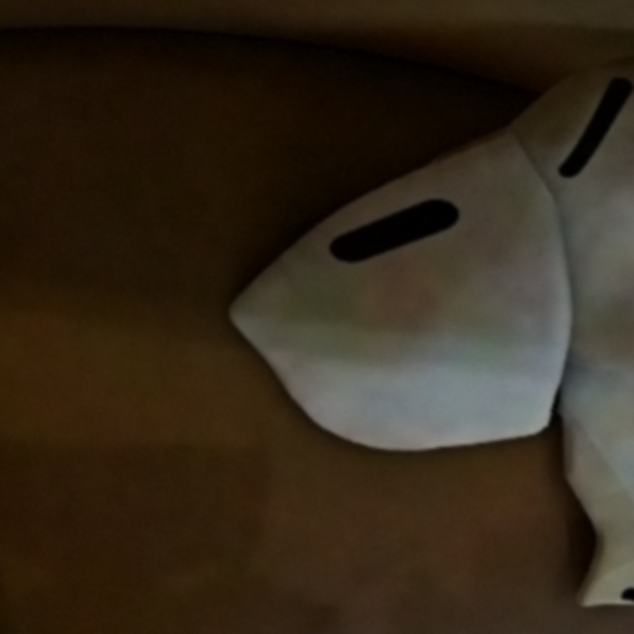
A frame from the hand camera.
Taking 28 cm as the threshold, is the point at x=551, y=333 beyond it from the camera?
No
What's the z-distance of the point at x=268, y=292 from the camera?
Close to 16.3 cm.
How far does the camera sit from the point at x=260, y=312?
About 16.6 cm from the camera.
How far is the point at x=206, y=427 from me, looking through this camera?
The camera is 17.8 cm from the point at x=206, y=427.
